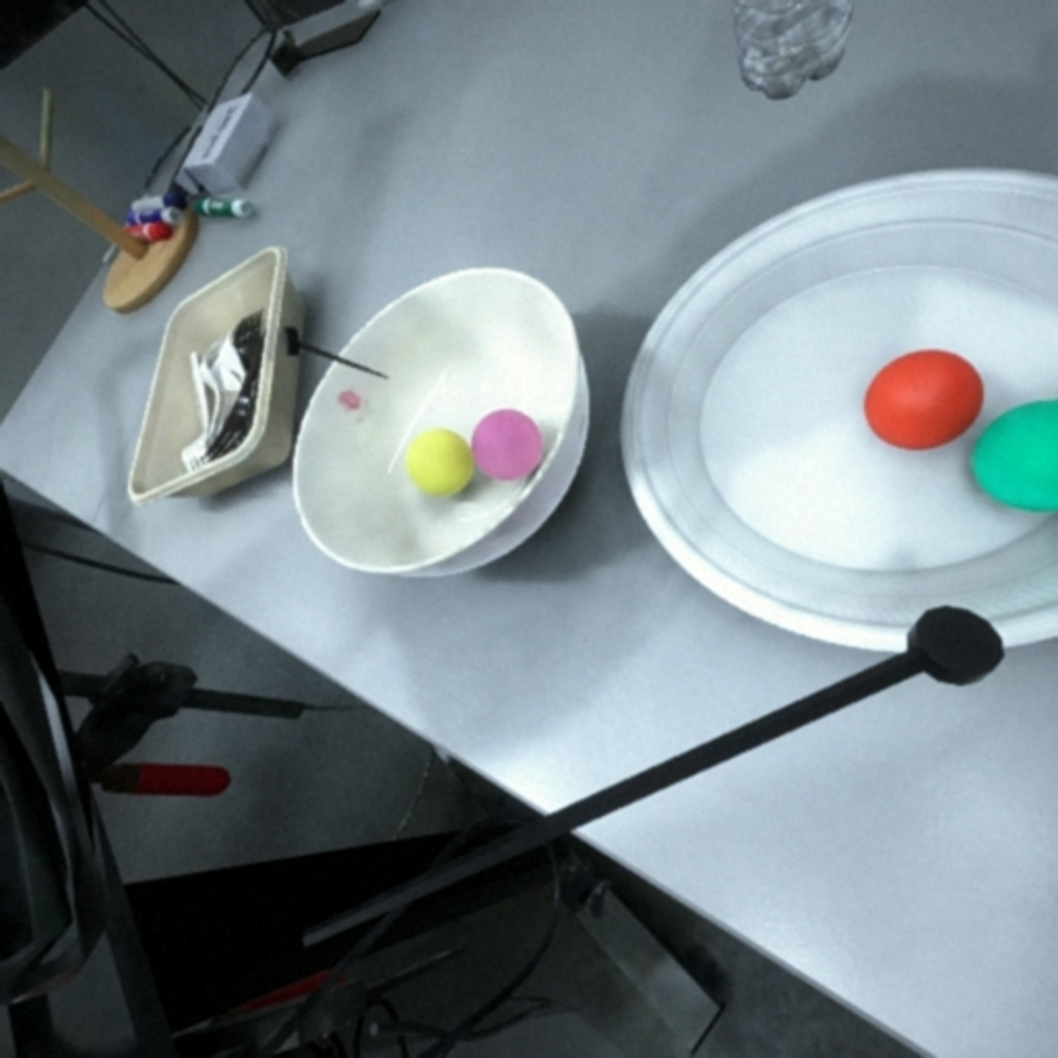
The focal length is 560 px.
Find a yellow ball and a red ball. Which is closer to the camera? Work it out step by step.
Yellow ball: pixel (441, 465), depth ≈ 31.2 cm
Red ball: pixel (928, 395), depth ≈ 21.0 cm
Compare the depths: 21.0 < 31.2
Closer: red ball
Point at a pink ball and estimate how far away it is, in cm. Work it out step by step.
Position in the image: (511, 432)
Edges: (471, 445), (543, 445)
Size in the image = 543 − 471 = 72 px
Real size ≈ 3.9 cm
Depth = focal length × real size ÷ size in the image = 560 × 3.9 ÷ 72 = 30.3 cm
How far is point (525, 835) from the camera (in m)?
0.065
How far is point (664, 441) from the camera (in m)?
0.278
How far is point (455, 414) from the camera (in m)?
0.362
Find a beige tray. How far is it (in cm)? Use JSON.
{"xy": [265, 439], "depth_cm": 41.1}
